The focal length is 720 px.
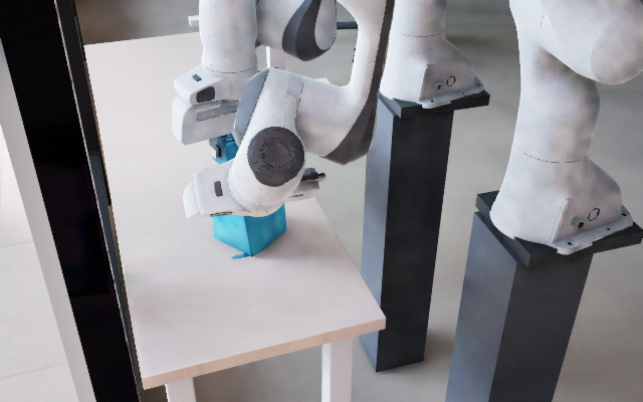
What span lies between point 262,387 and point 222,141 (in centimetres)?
91.2

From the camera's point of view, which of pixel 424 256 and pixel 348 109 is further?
pixel 424 256

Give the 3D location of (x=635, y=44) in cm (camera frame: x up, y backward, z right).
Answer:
(18.7, -85.4, 37.5)

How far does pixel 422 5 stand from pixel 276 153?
671 mm

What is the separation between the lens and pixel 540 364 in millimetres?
1258

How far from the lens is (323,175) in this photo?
103.3 centimetres

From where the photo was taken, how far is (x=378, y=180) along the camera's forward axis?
1643 mm

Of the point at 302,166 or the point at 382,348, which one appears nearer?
the point at 302,166

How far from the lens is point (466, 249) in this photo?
2.367 metres

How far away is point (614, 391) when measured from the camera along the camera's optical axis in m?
1.878

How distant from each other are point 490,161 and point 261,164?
2120mm

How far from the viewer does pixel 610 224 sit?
1.128 metres

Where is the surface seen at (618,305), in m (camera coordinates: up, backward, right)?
(-0.313, -2.151, 0.893)

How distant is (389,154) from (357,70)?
26.00 inches

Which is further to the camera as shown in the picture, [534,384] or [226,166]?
[534,384]

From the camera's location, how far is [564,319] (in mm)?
1206

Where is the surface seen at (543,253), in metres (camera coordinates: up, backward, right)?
(-0.079, -1.075, 0.333)

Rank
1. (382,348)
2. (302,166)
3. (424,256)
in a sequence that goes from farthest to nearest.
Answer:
1. (382,348)
2. (424,256)
3. (302,166)

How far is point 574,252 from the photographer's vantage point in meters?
1.096

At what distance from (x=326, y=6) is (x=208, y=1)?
0.178 m

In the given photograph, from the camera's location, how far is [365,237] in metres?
1.812

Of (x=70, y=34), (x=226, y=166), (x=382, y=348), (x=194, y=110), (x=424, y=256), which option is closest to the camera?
(x=226, y=166)

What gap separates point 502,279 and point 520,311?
0.063 m
